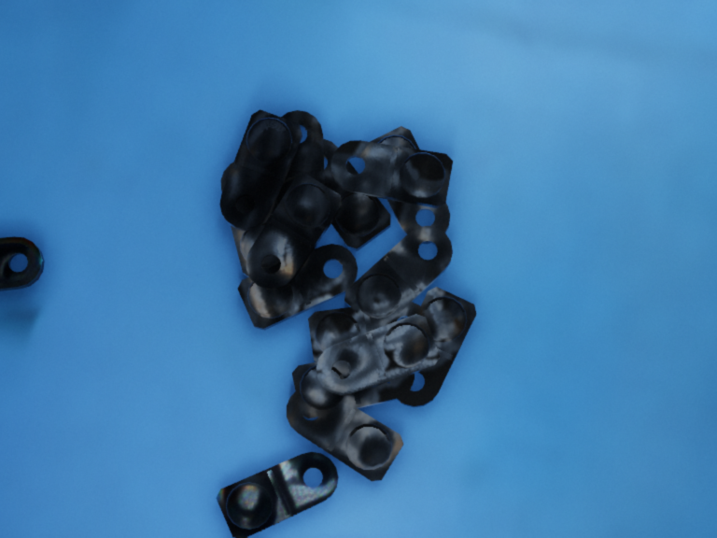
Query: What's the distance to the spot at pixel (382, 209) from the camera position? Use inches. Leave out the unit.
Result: 25.9
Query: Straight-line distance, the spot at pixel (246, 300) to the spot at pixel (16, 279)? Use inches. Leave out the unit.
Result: 3.3
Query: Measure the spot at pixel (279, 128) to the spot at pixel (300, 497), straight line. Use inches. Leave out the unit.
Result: 5.2
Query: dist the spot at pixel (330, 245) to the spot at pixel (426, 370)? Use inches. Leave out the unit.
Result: 2.3
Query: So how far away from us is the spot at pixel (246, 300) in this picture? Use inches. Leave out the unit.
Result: 25.7
